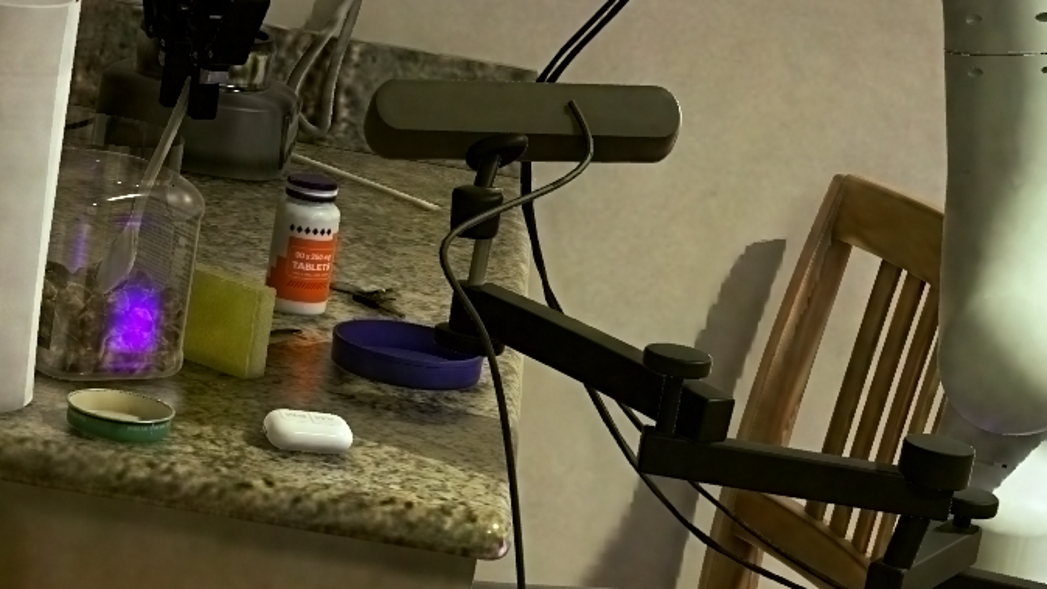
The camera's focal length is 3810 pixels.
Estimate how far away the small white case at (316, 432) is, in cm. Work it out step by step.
Physical span ≈ 6.2 cm
Edge pixels: (262, 427), (352, 436)
Apparent span = √((352 - 262)² + (436 - 427)²) = 90 px
Depth = focal length · physical span / apparent span = 3810 · 6.2 / 90 = 262.5 cm
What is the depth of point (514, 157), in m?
2.125
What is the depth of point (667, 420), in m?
1.969
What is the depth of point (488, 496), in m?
2.594
